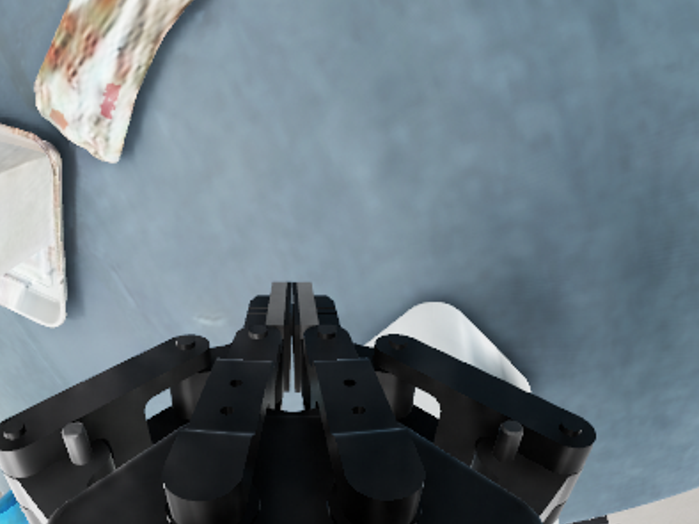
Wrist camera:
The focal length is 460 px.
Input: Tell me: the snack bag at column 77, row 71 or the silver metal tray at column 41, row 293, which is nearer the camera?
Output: The snack bag
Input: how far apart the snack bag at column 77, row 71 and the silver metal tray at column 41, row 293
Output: 0.234 metres
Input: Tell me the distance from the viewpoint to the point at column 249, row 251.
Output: 0.318 metres
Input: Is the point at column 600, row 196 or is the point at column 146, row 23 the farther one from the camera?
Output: The point at column 600, row 196
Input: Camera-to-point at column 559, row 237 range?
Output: 0.280 metres
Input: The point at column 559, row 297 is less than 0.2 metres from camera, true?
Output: No
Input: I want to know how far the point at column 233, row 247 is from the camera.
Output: 0.318 metres
